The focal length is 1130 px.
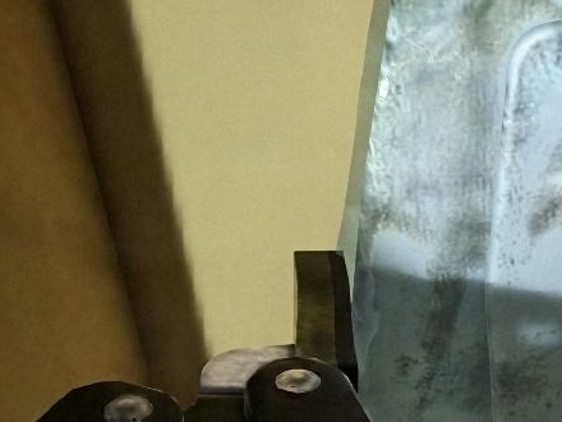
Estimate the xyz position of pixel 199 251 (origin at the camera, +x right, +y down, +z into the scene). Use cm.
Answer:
(-1.9, 1.0, 27.1)

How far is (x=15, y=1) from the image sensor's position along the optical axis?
23.3 centimetres

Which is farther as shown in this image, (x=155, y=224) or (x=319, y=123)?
(x=155, y=224)

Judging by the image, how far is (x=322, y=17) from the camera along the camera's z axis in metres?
0.231

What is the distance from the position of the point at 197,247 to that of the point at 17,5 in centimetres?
7.2

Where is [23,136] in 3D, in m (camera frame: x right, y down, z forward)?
(-0.053, -0.015, 0.236)

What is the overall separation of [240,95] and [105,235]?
5.3cm

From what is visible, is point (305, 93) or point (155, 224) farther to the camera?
point (155, 224)

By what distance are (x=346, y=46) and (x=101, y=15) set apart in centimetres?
5.4

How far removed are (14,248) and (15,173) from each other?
0.015 metres

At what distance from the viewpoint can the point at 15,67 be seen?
0.764ft

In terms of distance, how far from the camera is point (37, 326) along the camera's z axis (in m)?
0.242

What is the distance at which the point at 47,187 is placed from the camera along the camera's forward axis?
0.806 ft

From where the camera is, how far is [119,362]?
281 millimetres

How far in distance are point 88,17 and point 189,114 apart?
30mm

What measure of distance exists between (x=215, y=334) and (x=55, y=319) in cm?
4.8

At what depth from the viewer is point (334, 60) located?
0.235m

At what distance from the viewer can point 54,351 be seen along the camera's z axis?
24.9 centimetres

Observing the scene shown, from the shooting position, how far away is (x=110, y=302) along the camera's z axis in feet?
0.904

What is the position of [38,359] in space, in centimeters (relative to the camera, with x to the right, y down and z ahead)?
(-5.2, 3.2, 24.3)
